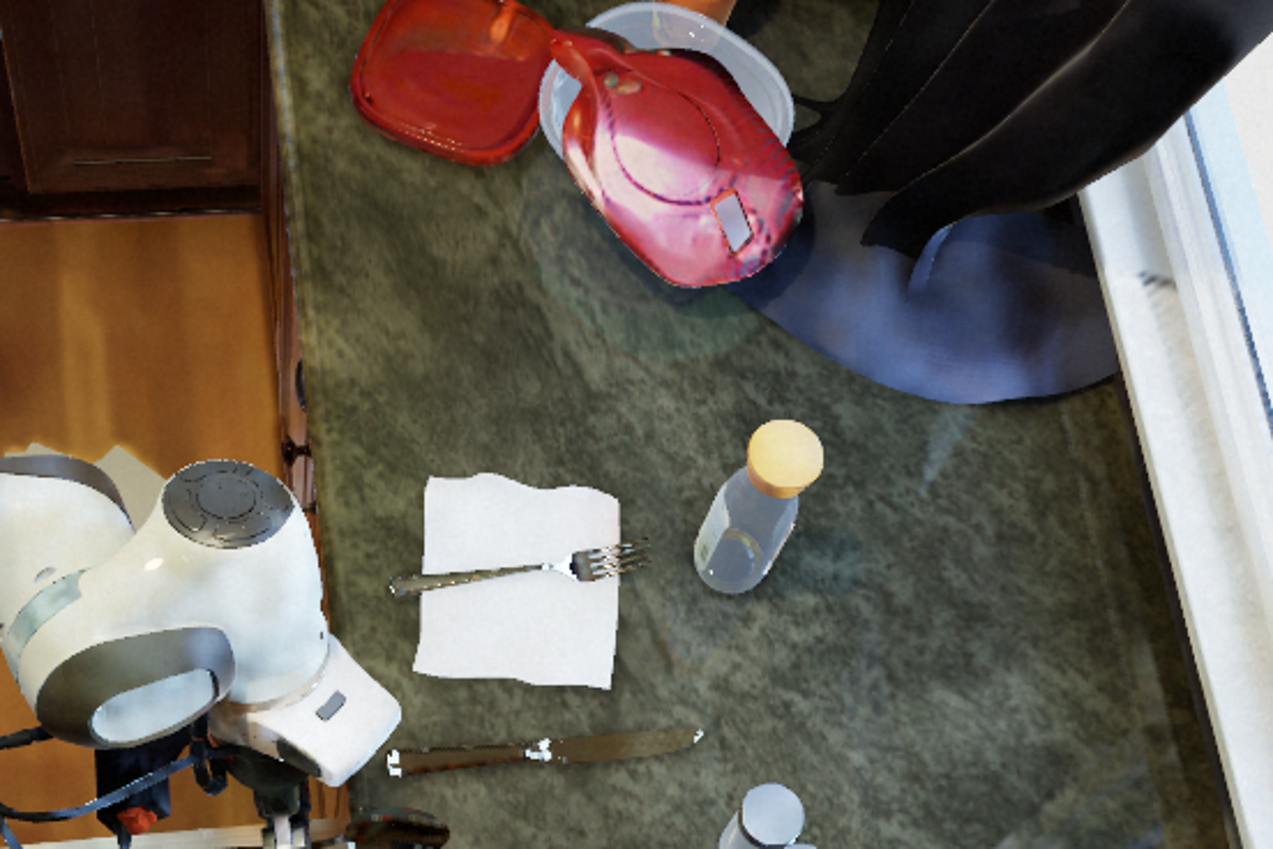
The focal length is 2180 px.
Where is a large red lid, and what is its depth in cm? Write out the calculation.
Location: (727, 190)
Edges: (577, 25), (758, 270)
Apparent span = √((758 - 577)² + (270 - 25)²) = 305 px
Real span ≈ 23.3 cm
Distance = focal length × real span / apparent span = 2180 × 23.3 / 305 = 166.5 cm
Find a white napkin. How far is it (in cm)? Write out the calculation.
Location: (579, 617)
Edges: (422, 619), (615, 632)
Apparent span = √((615 - 422)² + (632 - 619)²) = 193 px
Real span ≈ 14.3 cm
Distance = focal length × real span / apparent span = 2180 × 14.3 / 193 = 161.5 cm
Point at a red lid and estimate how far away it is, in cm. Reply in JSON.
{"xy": [418, 49], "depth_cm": 177.0}
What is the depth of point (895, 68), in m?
1.725
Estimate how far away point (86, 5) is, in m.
2.286
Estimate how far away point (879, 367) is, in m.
1.722
